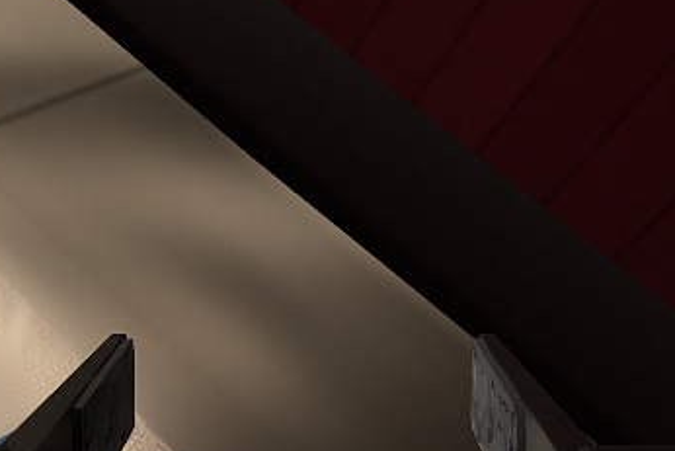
Query: Looking at this frame, how far are the fingertips from the spot at pixel 369,213?
Result: Roughly 17.7 inches.
Query: Report the distance the spot at pixel 295,289 lies ahead of the fingertips along the gripper's heading.
Result: Roughly 11.6 inches.
Query: Compared with the jaws, is the spot at pixel 295,289 on the left or the right?
Result: Left.
